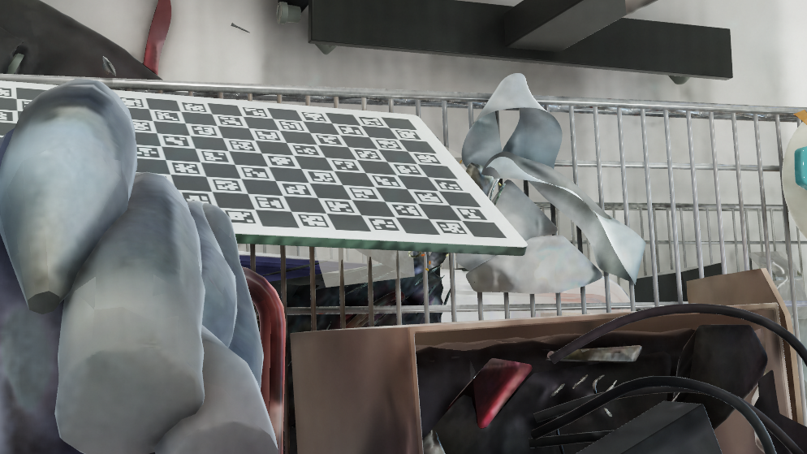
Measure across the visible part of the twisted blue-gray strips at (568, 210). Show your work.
True size ≈ 16.5 cm
Opposite edges: (483, 109), (628, 280)
Size in pixels = sqrt((628 - 483)^2 + (280 - 109)^2) = 224 px
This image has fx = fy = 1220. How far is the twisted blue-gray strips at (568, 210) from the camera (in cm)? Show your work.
Depth = focal length * true size / size in pixels = 1220 * 16.5 / 224 = 89.9 cm
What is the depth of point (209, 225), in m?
0.54
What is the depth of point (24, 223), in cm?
39.0
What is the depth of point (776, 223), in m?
1.79
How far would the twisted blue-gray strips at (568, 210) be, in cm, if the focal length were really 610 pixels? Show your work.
Depth = focal length * true size / size in pixels = 610 * 16.5 / 224 = 44.9 cm
